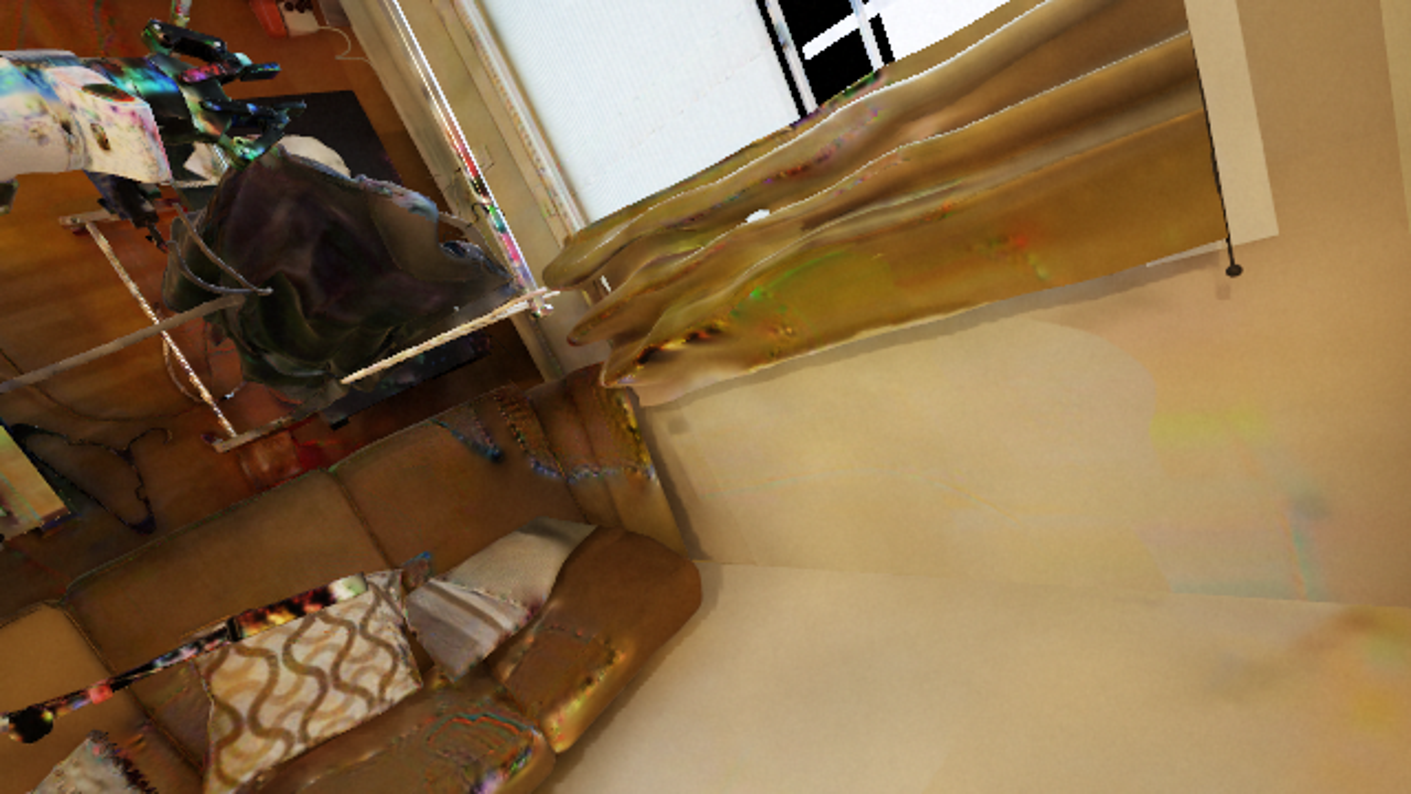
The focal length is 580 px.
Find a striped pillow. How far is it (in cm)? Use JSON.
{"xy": [437, 616], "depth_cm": 162.2}
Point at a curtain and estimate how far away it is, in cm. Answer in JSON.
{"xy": [1063, 179], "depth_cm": 100.6}
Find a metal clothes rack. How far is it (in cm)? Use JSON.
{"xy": [417, 60], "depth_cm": 72.6}
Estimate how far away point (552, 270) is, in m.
1.871
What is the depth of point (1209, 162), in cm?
92.6
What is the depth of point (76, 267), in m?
1.646
